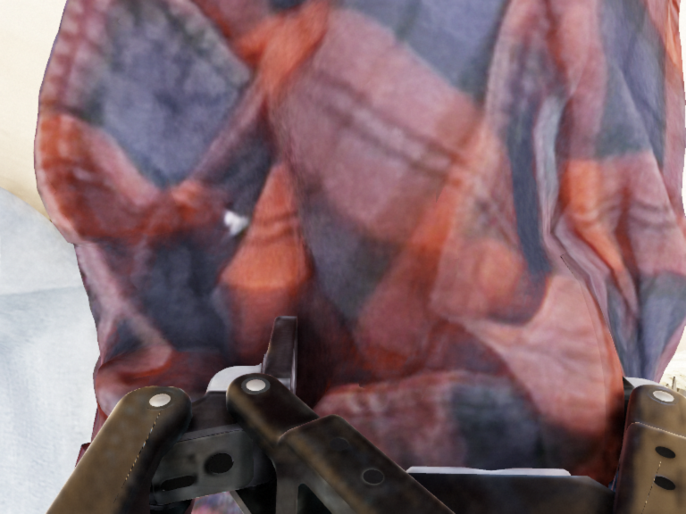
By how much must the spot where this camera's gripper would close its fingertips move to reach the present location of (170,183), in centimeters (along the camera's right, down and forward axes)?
(-8.1, -5.0, 0.7)

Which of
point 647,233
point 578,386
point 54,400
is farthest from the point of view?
point 54,400

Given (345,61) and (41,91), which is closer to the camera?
(345,61)

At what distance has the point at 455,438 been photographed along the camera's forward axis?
0.374 feet

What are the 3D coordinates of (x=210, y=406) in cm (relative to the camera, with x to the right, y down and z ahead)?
(-2.8, 3.2, 11.1)

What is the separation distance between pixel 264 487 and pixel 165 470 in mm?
22

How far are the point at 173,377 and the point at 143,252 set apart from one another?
4.5cm

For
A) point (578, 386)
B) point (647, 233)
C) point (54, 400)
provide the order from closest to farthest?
point (578, 386), point (647, 233), point (54, 400)

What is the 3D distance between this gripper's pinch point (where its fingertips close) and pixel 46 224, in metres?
0.18

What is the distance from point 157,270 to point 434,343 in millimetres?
97

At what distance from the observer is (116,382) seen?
138mm

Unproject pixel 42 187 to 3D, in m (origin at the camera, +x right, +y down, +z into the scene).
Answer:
(-0.087, -0.020, 0.151)

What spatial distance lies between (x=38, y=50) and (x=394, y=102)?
20.1 cm

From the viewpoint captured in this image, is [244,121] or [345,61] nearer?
[345,61]

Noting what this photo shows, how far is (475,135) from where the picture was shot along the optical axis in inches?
4.48

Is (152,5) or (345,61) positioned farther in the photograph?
(152,5)

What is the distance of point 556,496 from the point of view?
3.42 inches

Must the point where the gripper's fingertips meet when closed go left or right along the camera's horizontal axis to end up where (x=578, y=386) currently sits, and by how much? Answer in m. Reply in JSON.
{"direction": "right", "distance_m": 0.028}

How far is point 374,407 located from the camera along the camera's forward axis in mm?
116

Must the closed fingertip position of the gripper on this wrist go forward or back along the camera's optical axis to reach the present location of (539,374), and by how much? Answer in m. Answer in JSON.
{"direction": "back", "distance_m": 0.056}

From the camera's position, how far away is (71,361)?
0.810 feet

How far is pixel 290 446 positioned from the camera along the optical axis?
0.286 ft

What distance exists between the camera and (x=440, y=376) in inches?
4.44

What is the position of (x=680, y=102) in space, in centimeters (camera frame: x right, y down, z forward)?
(10.6, -4.9, 16.4)

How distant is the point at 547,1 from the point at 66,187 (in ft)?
0.45

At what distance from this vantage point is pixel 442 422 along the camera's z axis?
11.4 cm

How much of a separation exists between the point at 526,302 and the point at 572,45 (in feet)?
0.20
